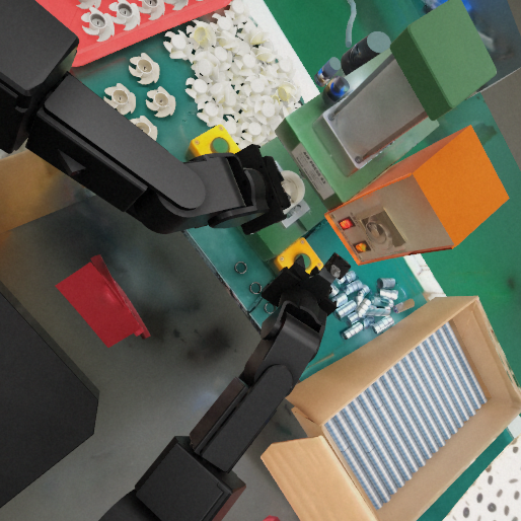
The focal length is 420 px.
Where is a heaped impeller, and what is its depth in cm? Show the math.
Location: (259, 89)
Edges: (244, 88), (270, 88)
Apparent size = 270 - 244 = 26 px
Real size ~ 4.5 cm
Depth = focal length * real size / apparent size = 420 * 4.5 / 26 = 72.7 cm
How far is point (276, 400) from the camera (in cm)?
53.9
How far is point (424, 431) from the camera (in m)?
0.872
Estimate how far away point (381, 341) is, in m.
0.839
